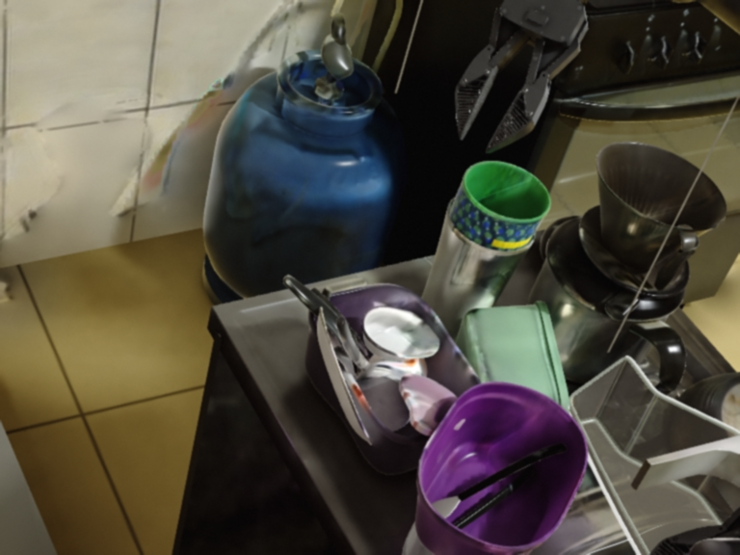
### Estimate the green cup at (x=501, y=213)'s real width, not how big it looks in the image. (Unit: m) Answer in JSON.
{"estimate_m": 0.09}

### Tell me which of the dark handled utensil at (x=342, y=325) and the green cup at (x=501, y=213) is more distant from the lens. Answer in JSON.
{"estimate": "green cup"}

